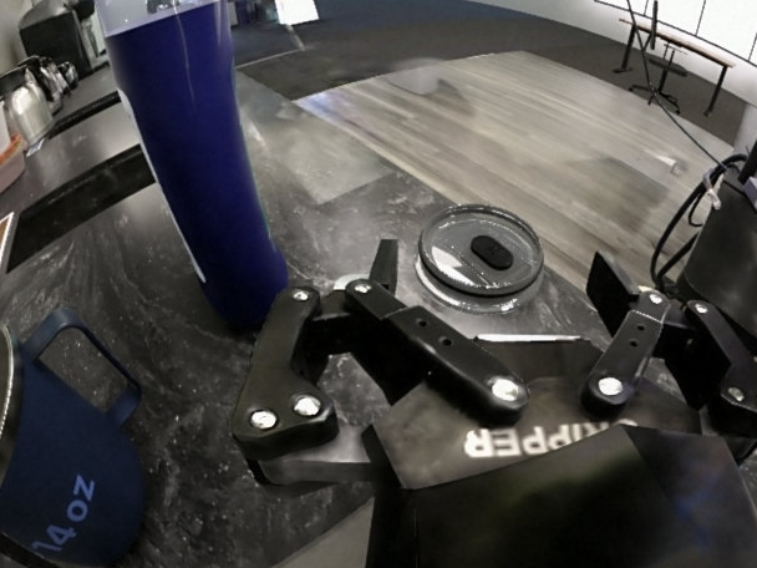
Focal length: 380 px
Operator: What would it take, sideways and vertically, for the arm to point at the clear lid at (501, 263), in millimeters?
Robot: 13 millimetres right, 31 millimetres down
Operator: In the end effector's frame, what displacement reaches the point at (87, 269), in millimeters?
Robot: 323 millimetres left, 35 millimetres down, 35 millimetres forward
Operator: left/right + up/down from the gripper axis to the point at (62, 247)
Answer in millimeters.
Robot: 390 millimetres left, 24 millimetres down
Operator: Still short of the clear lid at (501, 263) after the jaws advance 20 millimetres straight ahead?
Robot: yes
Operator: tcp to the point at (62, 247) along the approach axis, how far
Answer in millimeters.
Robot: approx. 57 millimetres
